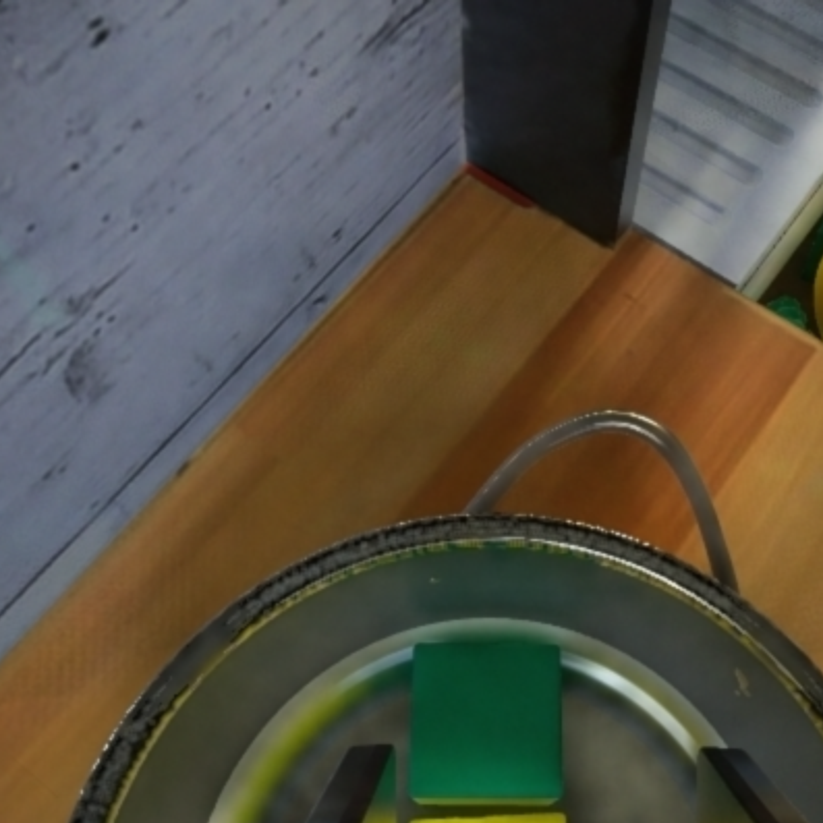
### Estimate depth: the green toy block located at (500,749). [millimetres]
171

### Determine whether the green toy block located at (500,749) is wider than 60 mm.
no

